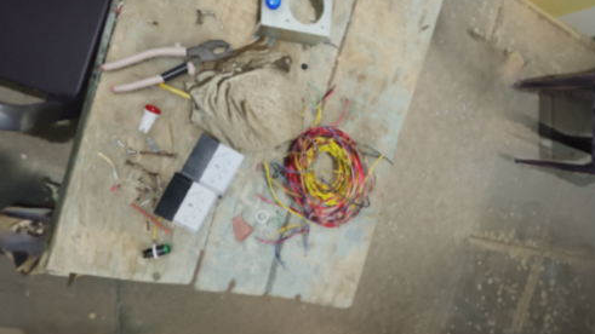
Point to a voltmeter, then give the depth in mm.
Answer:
(209,153), 587 mm

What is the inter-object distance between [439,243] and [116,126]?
71.02 inches

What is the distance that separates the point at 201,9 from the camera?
0.58 m

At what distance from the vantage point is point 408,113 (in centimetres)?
163.4

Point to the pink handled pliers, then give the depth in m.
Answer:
(210, 45), 0.588 m

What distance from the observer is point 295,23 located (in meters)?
0.58

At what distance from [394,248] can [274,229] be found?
1.24 metres

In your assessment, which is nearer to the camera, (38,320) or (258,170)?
(258,170)

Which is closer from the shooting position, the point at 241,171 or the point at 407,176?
the point at 241,171

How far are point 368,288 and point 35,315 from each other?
4.884 ft

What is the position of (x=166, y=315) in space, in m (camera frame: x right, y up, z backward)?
(-0.570, -0.648, -1.376)

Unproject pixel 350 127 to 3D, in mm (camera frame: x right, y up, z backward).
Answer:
(124, 91, -724)

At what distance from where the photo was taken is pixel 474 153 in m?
1.83

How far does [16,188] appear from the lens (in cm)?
113.0

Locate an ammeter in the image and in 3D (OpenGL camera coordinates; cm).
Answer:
(173, 205), at (-22.6, -7.0, -57.8)

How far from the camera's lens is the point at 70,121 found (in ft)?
3.79

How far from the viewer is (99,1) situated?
775 millimetres

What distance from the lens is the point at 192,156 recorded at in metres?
0.58

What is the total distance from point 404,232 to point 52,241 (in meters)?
1.58

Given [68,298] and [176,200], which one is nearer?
[176,200]
